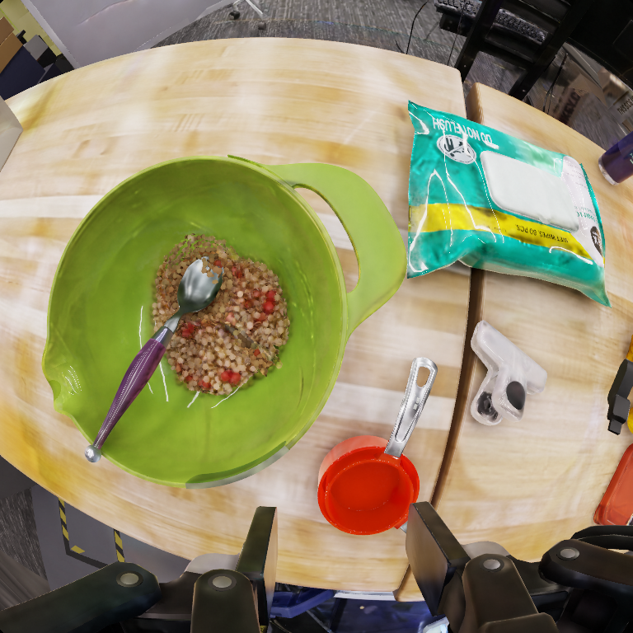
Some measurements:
How far is the green bowl at (86,372) from the end of the gripper fingers?
(a) 278 mm
(b) 189 mm
(c) 409 mm
(d) 601 mm
(b) 189 mm
If the hand keeps moving straight where it points, how far until the fingertips are level with the red measuring cup at (363,508)?
(a) 280 mm
(b) 134 mm
(b) 134 mm
Find the gripper-frame vertical offset from the pointing axis to the spot at pixel (248,307).
(a) up 98 mm
(b) down 98 mm
(a) up 98 mm
I'm trying to aim at the spoon at (192,287) — tell me the sideways and up/down shift.
(a) right 104 mm / up 113 mm
(b) left 104 mm / up 113 mm
(c) left 104 mm / down 113 mm
(d) right 104 mm / down 113 mm
(b) left 104 mm / up 113 mm
Should you shift left or right to be lined up with the lentils at (247,304)?
(a) right
(b) left
(b) left
How far away is the white clip at (510,364) from the hand's fingertips?
(a) 189 mm
(b) 356 mm
(a) 189 mm
Would you say the red measuring cup at (363,508) is left or right of the gripper?
(a) right
(b) left
(a) right
